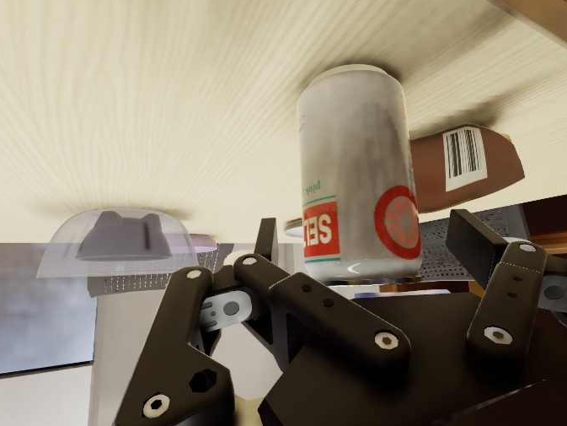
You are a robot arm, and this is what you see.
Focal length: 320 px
Q1. How far is the seltzer can from me, looking through this camera?
A) 146 mm
B) 320 mm
A1. A) 146 mm

Q2. What's the biggest dimension of the seltzer can?
A) 67 mm
B) 45 mm
C) 100 mm
A2. C) 100 mm

Q3. Q: distance between the translucent bowl located at 133,247 and the seltzer can located at 370,107?
A) 77 mm
B) 164 mm
C) 349 mm
D) 742 mm
A3. C) 349 mm

Q4. Wider than 30 mm? I mean the seltzer can.
A) No
B) Yes
A4. B) Yes

Q5. Let me know the depth of the translucent bowl.
A) 390 mm
B) 158 mm
C) 101 mm
D) 248 mm
A5. A) 390 mm

